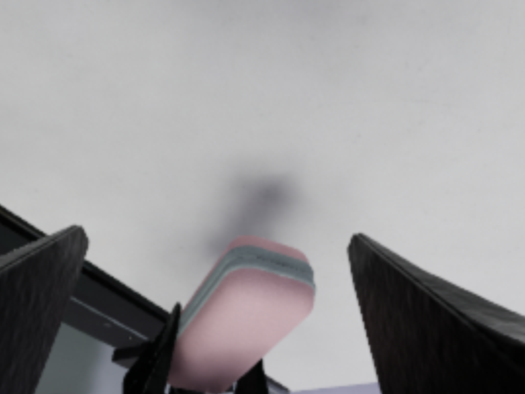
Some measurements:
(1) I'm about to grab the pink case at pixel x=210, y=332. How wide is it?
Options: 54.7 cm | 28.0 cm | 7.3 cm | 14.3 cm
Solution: 7.3 cm
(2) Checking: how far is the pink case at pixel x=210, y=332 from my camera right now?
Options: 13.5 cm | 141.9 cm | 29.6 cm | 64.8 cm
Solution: 29.6 cm
